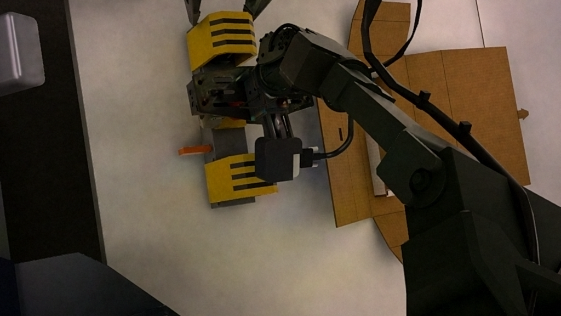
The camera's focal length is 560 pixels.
| true distance the orange bar at <183, 150> to pixel <155, 5> | 0.20 m |
| pixel <193, 48> depth | 0.71 m |
| depth at the orange bar at <183, 150> | 0.69 m |
| distance from camera to pixel <95, 35> | 0.68 m |
